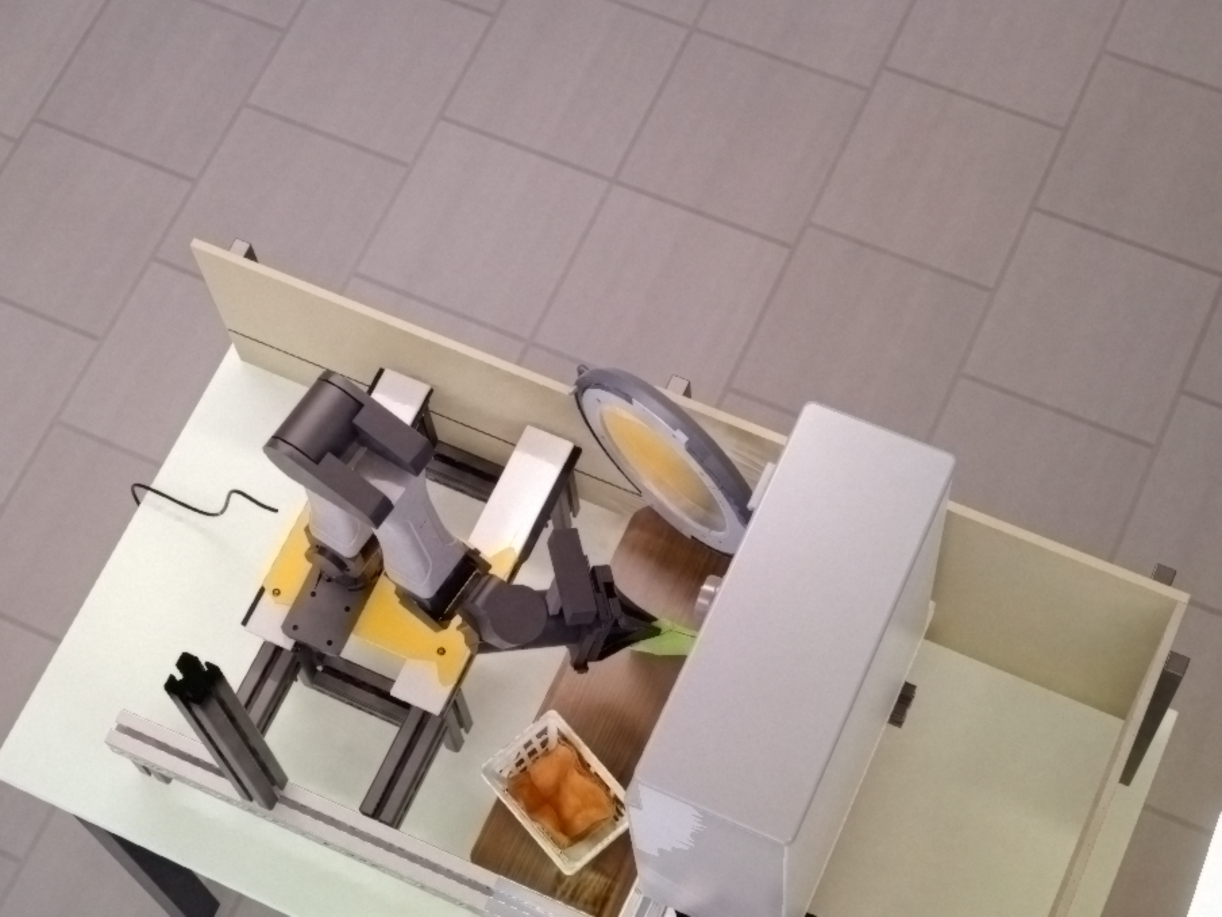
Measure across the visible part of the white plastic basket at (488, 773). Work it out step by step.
Physical size ~ 14.4 cm
Edges: (515, 738), (606, 845)
Size in the image = sqrt((606 - 515)**2 + (845 - 738)**2) = 140 px
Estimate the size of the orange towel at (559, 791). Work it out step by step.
Physical size ~ 9.5 cm
Edges: (534, 760), (593, 833)
Size in the image = sqrt((593 - 534)**2 + (833 - 760)**2) = 94 px
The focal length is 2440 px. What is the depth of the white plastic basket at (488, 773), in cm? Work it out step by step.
Distance from the camera = focal length * physical size / size in the image = 2440 * 14.4 / 140 = 251.0 cm
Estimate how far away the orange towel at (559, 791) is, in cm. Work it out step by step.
Distance from the camera = focal length * physical size / size in the image = 2440 * 9.5 / 94 = 246.6 cm
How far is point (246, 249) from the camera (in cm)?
259.2
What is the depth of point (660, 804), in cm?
205.3
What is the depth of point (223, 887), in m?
3.385
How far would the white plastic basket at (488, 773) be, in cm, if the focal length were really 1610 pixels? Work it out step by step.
Distance from the camera = focal length * physical size / size in the image = 1610 * 14.4 / 140 = 165.6 cm
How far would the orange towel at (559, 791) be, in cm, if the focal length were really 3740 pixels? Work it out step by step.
Distance from the camera = focal length * physical size / size in the image = 3740 * 9.5 / 94 = 378.0 cm
